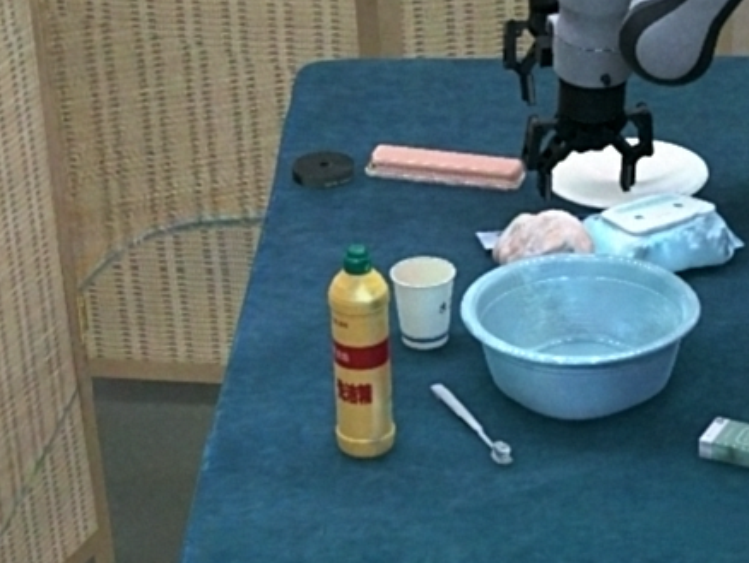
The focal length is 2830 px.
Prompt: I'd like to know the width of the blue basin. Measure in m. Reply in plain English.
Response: I'd put it at 0.22 m.

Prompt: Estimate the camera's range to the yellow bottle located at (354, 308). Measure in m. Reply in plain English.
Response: It's roughly 2.95 m from the lens.

